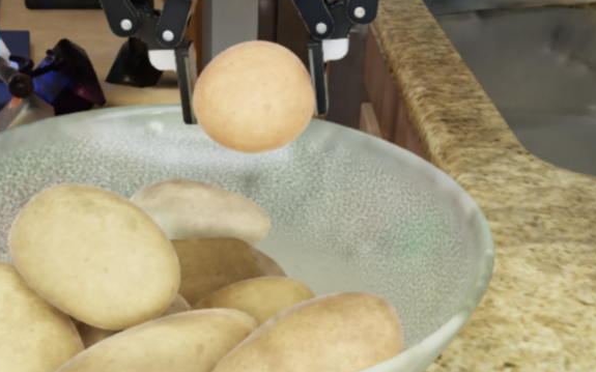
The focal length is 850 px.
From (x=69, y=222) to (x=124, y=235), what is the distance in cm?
2.5

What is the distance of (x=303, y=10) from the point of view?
393 mm

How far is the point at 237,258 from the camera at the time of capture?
47.3 cm

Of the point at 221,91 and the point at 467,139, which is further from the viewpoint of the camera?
the point at 467,139

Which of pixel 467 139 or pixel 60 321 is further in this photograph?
pixel 467 139

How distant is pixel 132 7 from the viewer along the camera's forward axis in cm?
39.7

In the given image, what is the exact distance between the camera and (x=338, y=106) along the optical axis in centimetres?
187.8

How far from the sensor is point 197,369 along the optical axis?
0.34 metres

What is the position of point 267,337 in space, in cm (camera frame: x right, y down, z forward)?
(-1.2, 6.0, 33.7)

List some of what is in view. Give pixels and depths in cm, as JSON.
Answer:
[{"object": "round potato", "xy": [266, 106], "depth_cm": 38.1}]

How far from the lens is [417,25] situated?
1.15m

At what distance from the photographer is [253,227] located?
1.623 feet

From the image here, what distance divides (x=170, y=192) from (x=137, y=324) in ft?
0.47

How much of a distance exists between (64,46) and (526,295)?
620 millimetres

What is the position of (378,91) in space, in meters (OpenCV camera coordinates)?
(0.125, -0.146, 1.302)

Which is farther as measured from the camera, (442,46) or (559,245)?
(442,46)

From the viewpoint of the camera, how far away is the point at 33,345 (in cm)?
35.9

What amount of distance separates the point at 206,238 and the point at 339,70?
143.0 centimetres
